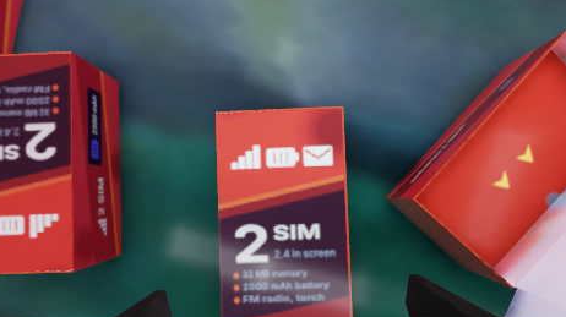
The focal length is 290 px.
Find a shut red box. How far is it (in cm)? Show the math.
Position in the image: (256, 163)
Opposite edges: (219, 224), (347, 221)
Size in the image = √((347 − 219)² + (224 − 221)²) = 128 px
True size ≈ 7.9 cm
Distance = focal length × true size / size in the image = 290 × 7.9 / 128 = 17.9 cm
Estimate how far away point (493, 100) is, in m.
0.193
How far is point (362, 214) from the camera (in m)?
0.232
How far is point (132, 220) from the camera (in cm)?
23.7
